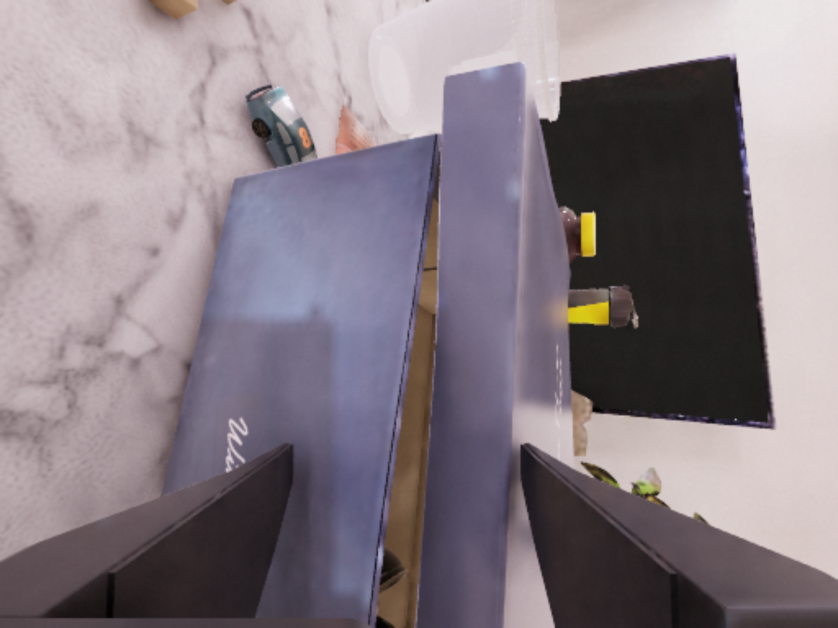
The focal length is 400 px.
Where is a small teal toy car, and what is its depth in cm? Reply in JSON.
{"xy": [283, 116], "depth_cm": 21.8}
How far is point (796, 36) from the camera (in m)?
1.174
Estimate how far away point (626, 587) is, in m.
0.067
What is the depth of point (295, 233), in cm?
17.4
